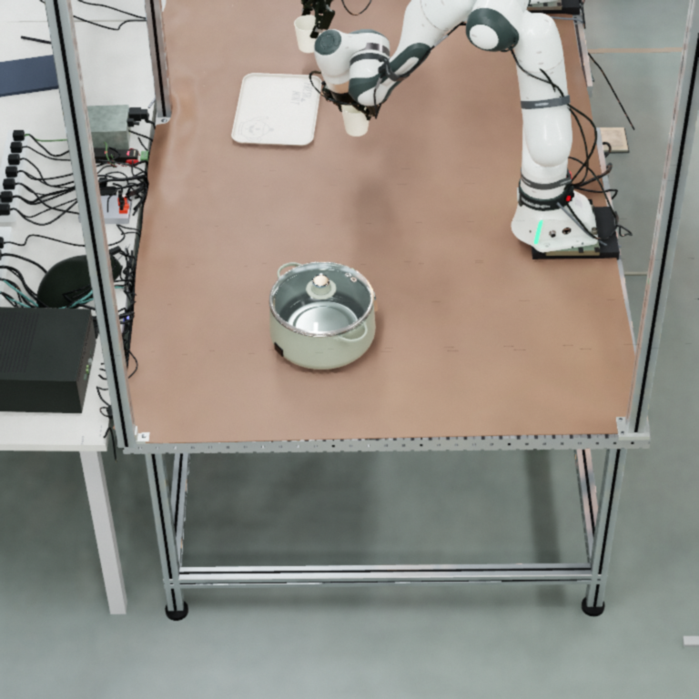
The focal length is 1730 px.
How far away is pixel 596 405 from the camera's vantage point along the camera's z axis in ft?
13.054

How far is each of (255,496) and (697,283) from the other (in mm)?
1567

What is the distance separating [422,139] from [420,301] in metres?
0.622

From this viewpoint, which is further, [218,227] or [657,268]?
[218,227]

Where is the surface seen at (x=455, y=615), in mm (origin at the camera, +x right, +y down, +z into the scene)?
(274, 689, 4479)

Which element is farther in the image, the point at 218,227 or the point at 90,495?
the point at 218,227

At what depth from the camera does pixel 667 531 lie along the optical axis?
4.662 meters

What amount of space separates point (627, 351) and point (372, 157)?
0.934 meters

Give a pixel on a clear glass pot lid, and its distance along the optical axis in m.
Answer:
[320, 291], 4.004 m

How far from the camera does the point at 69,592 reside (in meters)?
4.546

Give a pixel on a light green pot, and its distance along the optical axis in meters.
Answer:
(345, 349), 4.009 meters

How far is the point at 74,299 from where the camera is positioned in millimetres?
4230

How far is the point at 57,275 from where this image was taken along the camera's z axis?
4.262m

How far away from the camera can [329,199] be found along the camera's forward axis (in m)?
4.488

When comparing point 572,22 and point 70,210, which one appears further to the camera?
point 572,22

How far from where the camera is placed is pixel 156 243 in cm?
437.8

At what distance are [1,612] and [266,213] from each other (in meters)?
1.246

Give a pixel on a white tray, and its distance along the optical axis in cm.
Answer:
(285, 124), 469.9 cm

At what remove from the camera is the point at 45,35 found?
16.502ft

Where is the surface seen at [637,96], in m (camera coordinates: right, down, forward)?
(0.994, -0.875, 5.976)
